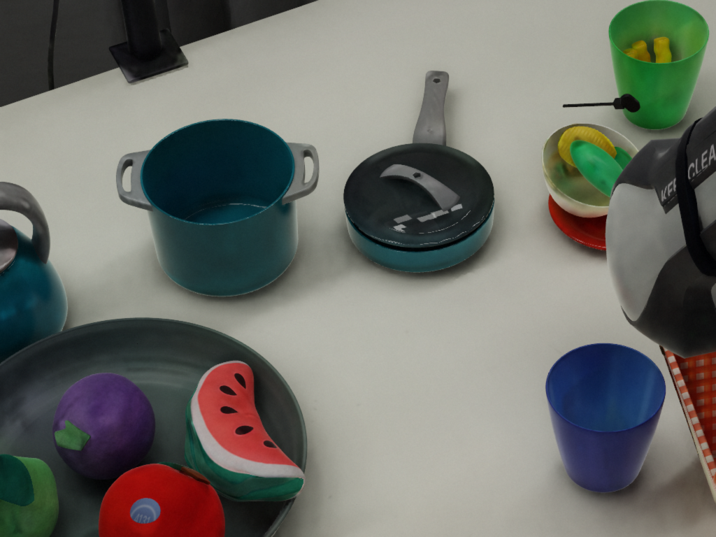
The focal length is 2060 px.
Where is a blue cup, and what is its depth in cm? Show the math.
Location: (582, 387)
Edges: (578, 485), (618, 344)
Span in the image = √((618 − 578)² + (485 − 344)²) = 147 px
Actual span ≈ 9.8 cm
Depth = focal length × actual span ÷ span in the image = 2060 × 9.8 ÷ 147 = 137.3 cm
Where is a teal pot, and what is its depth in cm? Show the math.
Location: (248, 198)
Edges: (116, 173), (297, 230)
Span in the image = √((297 − 116)² + (230 − 173)²) = 190 px
Actual span ≈ 13.9 cm
Depth = focal length × actual span ÷ span in the image = 2060 × 13.9 ÷ 190 = 150.7 cm
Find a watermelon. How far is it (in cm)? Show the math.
Location: (219, 398)
Edges: (187, 465), (263, 427)
Span in the image = √((263 − 187)² + (465 − 427)²) = 85 px
Actual span ≈ 5.7 cm
Depth = focal length × actual span ÷ span in the image = 2060 × 5.7 ÷ 85 = 138.1 cm
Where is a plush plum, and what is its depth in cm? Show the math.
Location: (100, 447)
Edges: (66, 463), (140, 389)
Span in the image = √((140 − 66)² + (463 − 389)²) = 105 px
Actual span ≈ 7.0 cm
Depth = focal length × actual span ÷ span in the image = 2060 × 7.0 ÷ 105 = 137.3 cm
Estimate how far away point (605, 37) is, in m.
1.709
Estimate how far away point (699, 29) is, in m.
1.601
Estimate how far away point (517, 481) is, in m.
1.388
